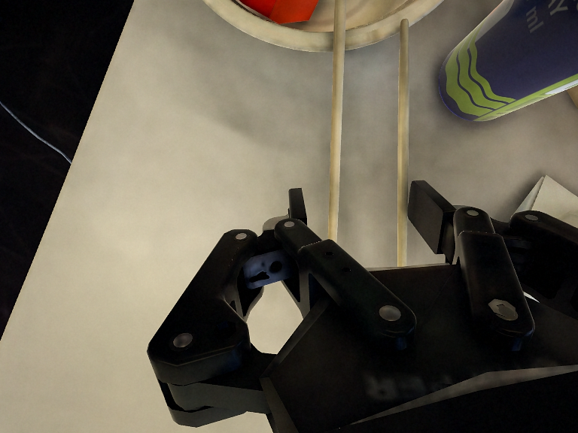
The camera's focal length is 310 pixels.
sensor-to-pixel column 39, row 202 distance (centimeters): 98.9
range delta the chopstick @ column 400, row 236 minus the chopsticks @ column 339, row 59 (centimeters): 2.9
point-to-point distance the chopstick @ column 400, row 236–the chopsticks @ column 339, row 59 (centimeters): 9.3
